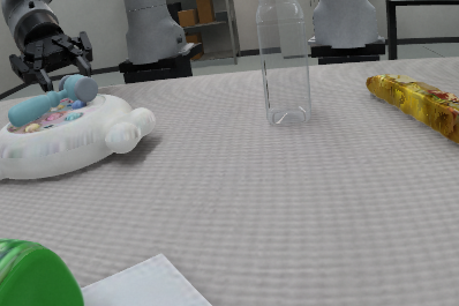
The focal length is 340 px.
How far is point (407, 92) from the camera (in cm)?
35.5
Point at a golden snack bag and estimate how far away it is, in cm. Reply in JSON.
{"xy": [446, 107], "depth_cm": 28.8}
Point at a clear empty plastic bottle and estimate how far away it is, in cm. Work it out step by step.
Position in the image: (275, 38)
Opposite edges: (259, 48), (306, 43)
Size in the image = sqrt((306 - 259)**2 + (48 - 43)**2) = 47 px
Physical size ~ 5.4 cm
Depth = focal length * physical size / size in the image = 340 * 5.4 / 47 = 39.1 cm
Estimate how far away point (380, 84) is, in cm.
41.2
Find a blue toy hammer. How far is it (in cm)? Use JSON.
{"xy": [29, 107], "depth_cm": 39.4}
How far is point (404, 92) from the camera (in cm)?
36.1
